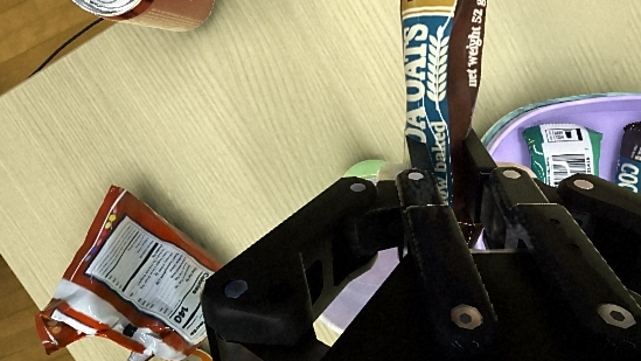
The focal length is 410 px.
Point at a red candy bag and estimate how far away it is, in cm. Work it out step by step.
Position in the image: (117, 259)
Edges: (71, 263), (204, 340)
Apparent size = sqrt((204 - 71)^2 + (340 - 263)^2) = 154 px
Real size ≈ 11.8 cm
Depth = focal length * real size / apparent size = 410 * 11.8 / 154 = 31.4 cm
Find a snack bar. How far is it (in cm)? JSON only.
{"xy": [445, 56], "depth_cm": 15.0}
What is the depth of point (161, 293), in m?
0.317
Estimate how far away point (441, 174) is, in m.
0.151
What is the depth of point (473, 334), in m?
0.068
